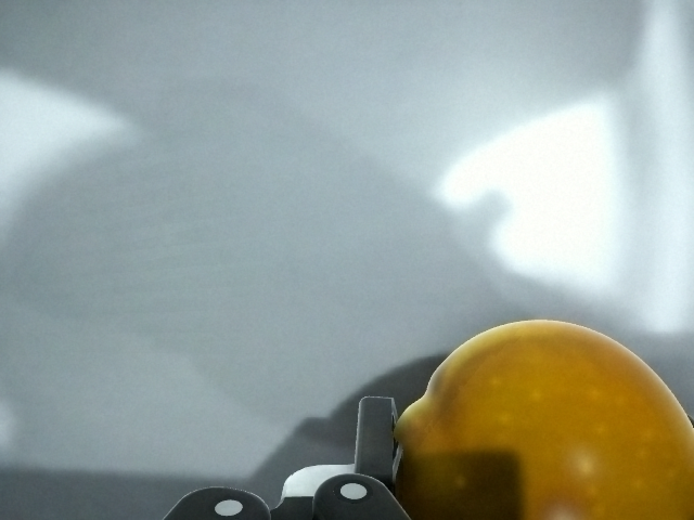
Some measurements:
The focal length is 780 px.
Depth to point (526, 190), please. Use centimeters. Estimated at 17.7 cm.
Point (333, 122) — depth (centimeters)? The depth is 17.5 cm.
What's the distance from my viewpoint to point (76, 446) (centimeters)? I'd estimate 19.5 cm.
What's the 3D distance point (380, 249) to point (333, 122) (centimeters)? About 3.1 cm.
